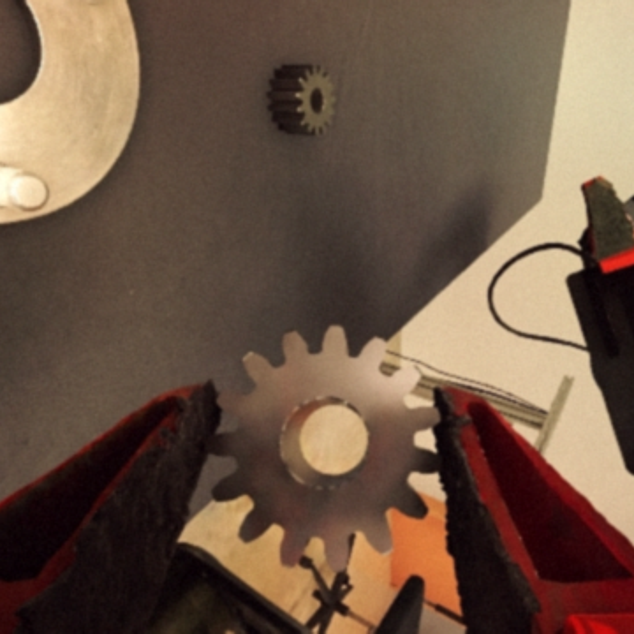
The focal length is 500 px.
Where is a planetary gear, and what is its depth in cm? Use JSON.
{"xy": [273, 479], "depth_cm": 8.6}
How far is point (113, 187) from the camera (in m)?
0.242
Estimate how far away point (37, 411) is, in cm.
23.4
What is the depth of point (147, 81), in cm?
24.5
